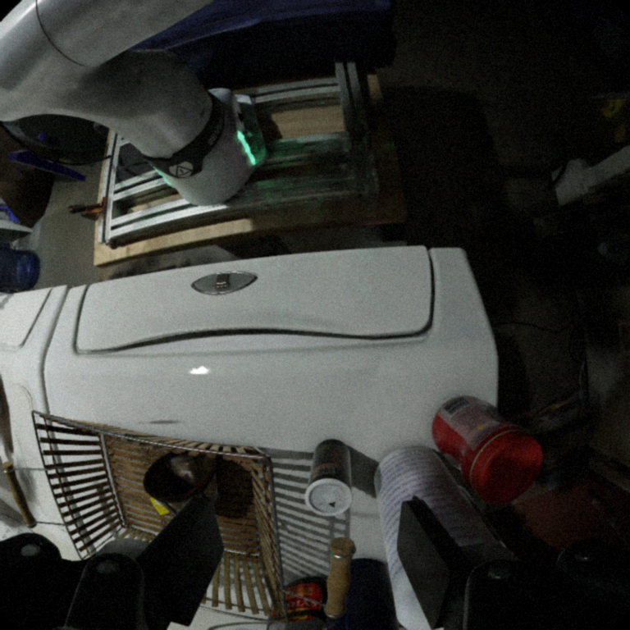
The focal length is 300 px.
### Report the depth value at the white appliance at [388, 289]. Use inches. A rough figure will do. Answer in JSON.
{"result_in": 14}

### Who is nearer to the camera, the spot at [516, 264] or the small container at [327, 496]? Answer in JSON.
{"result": "small container at [327, 496]"}

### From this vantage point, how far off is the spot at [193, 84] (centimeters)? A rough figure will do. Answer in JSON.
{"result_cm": 23}

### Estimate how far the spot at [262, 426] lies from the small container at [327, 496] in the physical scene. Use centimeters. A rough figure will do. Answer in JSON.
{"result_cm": 12}

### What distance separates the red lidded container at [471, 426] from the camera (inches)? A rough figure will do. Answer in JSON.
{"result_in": 9}

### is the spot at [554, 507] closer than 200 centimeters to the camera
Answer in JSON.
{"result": true}

